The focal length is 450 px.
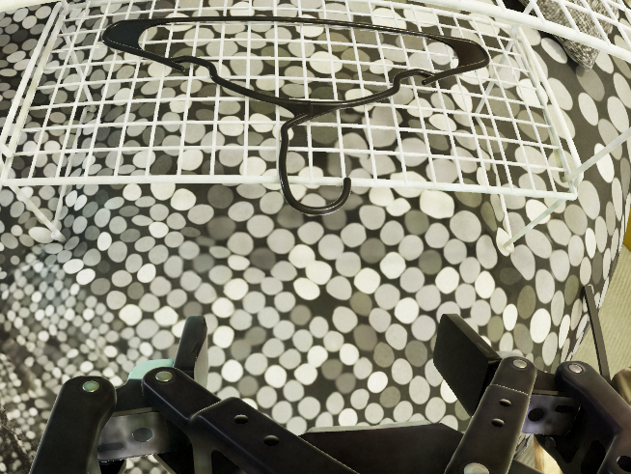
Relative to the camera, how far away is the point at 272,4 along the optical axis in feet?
2.16

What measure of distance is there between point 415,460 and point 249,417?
0.119 feet

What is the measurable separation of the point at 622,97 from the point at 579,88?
0.15 metres

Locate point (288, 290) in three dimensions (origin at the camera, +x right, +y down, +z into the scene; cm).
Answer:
(-2.8, 5.7, 47.8)

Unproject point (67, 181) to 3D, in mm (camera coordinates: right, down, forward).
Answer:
(-206, -48, 334)

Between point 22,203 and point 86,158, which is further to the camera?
point 86,158

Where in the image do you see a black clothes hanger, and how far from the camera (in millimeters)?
(120, 39), 395 millimeters

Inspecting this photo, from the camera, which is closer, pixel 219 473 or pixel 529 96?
pixel 219 473

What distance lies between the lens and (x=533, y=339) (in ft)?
1.77

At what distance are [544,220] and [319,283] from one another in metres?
0.35

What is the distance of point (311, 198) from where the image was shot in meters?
0.54

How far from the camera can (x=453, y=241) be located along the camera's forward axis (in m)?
0.53

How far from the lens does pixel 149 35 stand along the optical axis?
1.909 feet

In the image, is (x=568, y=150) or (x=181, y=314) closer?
(x=181, y=314)

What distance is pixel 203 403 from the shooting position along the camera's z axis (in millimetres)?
96

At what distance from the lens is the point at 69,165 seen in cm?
53.7

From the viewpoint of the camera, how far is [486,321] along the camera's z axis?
516mm

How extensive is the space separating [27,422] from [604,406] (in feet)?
1.66
